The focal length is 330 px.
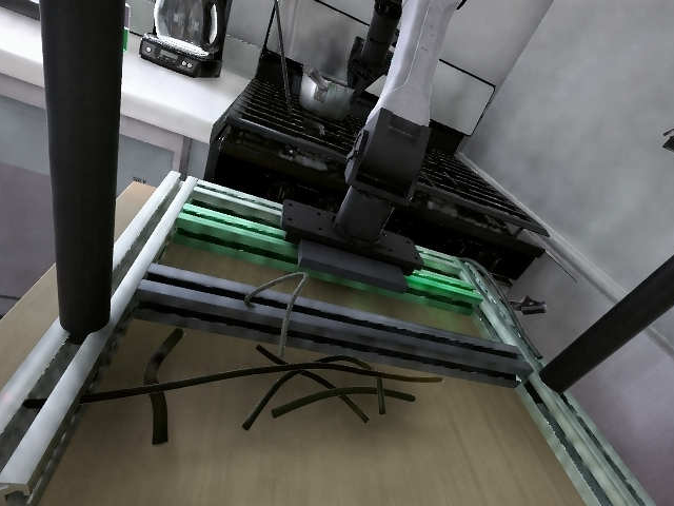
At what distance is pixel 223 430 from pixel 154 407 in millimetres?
53

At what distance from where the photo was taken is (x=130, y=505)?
191mm

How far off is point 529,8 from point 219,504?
1.501 meters

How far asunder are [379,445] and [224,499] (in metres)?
0.134

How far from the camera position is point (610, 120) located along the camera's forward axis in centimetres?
83.0

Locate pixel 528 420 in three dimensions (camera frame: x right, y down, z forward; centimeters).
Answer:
(21.5, 19.0, 39.2)

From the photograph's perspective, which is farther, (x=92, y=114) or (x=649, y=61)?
(x=649, y=61)

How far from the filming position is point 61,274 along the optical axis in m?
0.193

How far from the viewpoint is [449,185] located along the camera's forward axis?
1063 millimetres

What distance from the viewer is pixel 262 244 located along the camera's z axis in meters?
0.405

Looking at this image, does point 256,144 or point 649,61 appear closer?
point 256,144

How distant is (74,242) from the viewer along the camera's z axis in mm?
181

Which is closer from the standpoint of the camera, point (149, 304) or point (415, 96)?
point (149, 304)

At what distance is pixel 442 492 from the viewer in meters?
0.279

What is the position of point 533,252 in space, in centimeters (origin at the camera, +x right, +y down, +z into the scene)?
(45.5, -0.1, 80.7)

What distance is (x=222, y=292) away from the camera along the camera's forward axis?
0.317m

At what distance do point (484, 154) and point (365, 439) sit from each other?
1.189 metres
